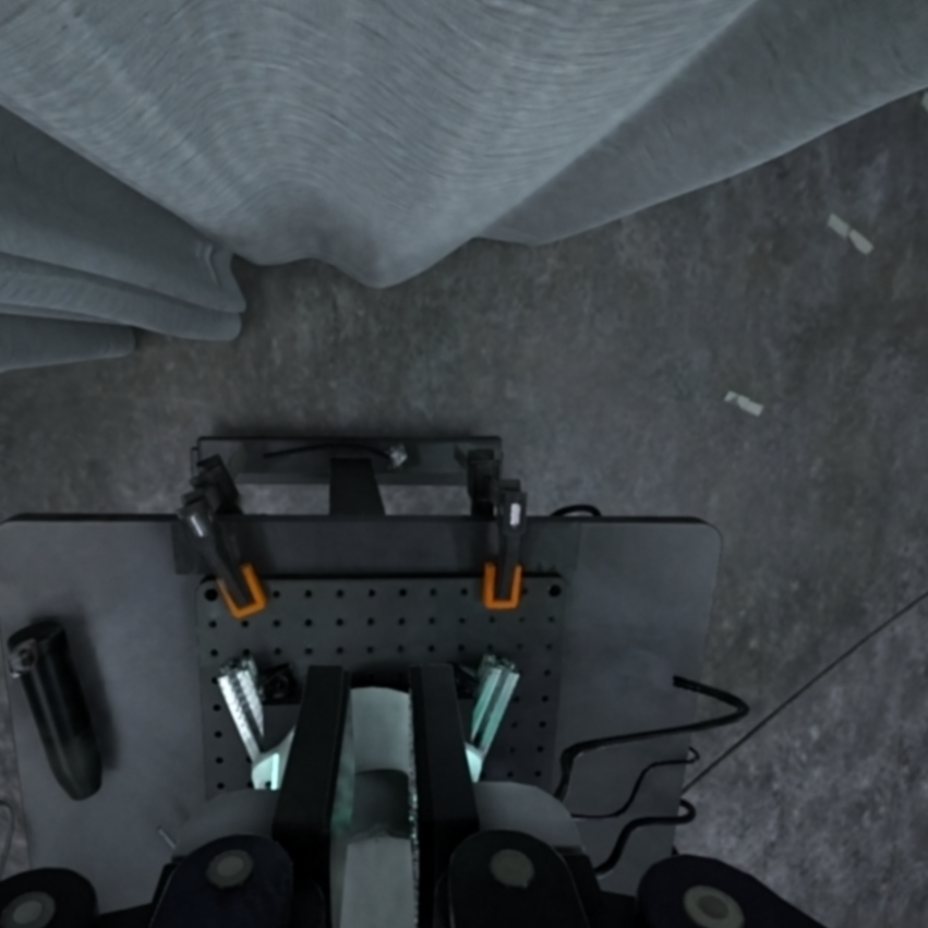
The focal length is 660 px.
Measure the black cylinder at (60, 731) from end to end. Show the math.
Real span ~ 15.2 cm
Endpoints: (29, 624), (81, 800)
Apparent span = sqrt((81 - 29)**2 + (800 - 624)**2) = 184 px
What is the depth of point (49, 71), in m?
0.26
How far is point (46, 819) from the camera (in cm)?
57.7
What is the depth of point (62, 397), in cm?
130.1
